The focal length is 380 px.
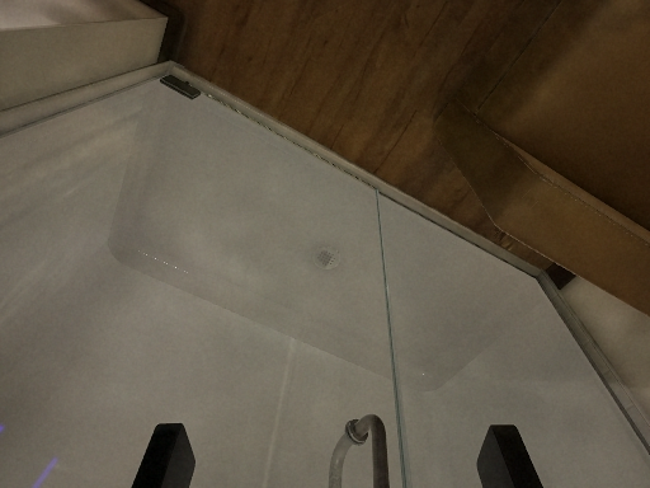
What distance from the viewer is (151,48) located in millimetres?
1019

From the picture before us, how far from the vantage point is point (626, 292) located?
2.197 feet

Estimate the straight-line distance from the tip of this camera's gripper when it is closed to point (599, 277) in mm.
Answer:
712

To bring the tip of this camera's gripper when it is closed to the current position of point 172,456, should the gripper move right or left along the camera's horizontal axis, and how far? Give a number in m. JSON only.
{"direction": "left", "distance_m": 0.043}

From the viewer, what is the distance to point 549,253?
640 millimetres

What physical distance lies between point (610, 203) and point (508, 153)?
0.35 meters

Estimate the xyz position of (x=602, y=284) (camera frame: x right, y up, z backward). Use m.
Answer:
(0.485, -0.070, -0.664)

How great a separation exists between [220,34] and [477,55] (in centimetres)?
77.3

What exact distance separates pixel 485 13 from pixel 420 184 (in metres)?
0.53

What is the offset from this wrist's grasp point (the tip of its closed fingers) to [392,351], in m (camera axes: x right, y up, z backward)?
(0.125, -0.150, -0.590)

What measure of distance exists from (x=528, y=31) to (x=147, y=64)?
96.2 centimetres

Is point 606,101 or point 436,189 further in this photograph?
point 436,189

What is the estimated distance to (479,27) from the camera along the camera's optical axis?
1.09 meters

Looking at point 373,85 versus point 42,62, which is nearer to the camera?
point 42,62

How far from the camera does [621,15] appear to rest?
0.66 metres

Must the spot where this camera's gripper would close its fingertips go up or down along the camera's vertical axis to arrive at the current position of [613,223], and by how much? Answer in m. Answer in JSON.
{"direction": "up", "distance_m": 0.085}

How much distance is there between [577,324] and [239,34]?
1.41m

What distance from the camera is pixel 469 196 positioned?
4.471 feet

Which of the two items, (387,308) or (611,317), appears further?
(611,317)

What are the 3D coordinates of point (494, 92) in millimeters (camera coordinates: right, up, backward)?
(386, 346, -865)

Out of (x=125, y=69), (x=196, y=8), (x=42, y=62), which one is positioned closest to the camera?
(x=42, y=62)

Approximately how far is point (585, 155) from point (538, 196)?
0.991 feet

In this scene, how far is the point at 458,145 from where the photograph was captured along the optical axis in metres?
0.90

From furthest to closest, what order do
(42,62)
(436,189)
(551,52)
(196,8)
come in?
(436,189)
(196,8)
(551,52)
(42,62)

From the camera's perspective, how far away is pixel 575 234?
0.62m

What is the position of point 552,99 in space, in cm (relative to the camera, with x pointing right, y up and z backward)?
(44.2, 28.0, -73.6)

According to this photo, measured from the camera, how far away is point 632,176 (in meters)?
0.80
